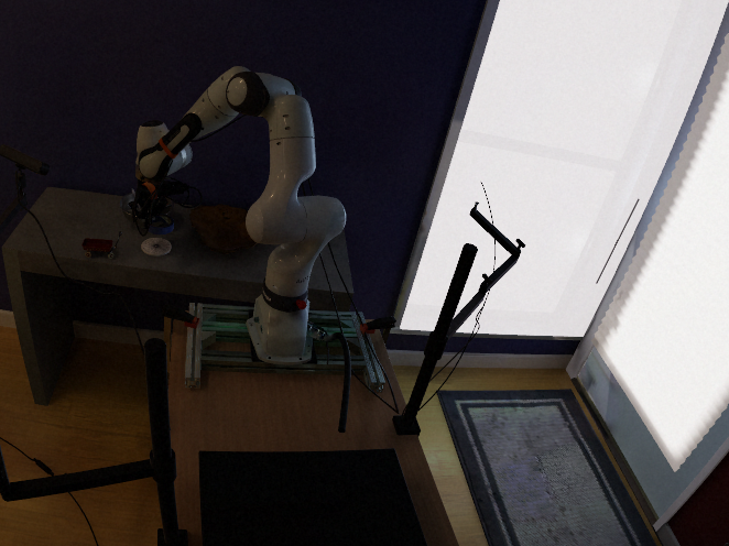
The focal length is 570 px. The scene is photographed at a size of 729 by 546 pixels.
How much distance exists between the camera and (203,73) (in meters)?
1.829

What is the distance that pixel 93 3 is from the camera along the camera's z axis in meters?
1.621

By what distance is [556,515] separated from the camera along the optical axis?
2.117 metres

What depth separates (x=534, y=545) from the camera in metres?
1.982

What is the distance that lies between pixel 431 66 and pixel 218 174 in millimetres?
875

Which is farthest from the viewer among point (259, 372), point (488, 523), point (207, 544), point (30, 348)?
point (488, 523)

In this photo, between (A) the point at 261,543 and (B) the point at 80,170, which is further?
(B) the point at 80,170

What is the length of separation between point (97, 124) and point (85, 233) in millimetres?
407

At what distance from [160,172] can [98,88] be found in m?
0.613

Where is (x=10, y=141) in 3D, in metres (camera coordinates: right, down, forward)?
(-1.360, -0.469, 1.848)

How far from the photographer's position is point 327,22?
1.784 metres

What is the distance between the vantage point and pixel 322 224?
135.1 cm

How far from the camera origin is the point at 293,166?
130.0cm

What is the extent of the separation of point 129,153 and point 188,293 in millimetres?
605

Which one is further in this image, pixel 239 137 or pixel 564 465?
pixel 564 465

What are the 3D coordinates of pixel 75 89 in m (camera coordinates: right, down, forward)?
(-1.044, -0.629, 1.784)

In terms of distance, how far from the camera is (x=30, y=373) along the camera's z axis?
194.2 cm
